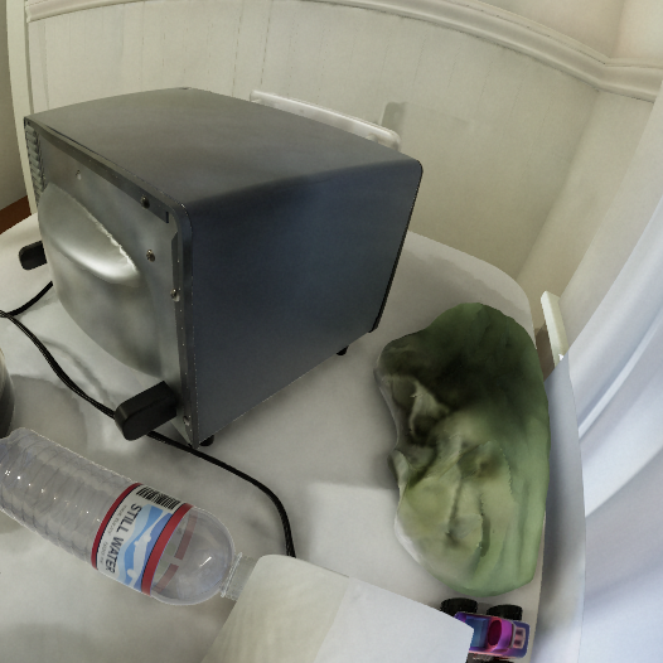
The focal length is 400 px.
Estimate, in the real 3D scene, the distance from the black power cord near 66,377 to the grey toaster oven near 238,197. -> ~0.222 metres.
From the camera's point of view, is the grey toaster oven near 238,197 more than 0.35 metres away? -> No.
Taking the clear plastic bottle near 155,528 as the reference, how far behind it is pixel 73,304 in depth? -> ~0.064 metres.
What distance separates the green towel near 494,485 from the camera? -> ~0.294 metres.
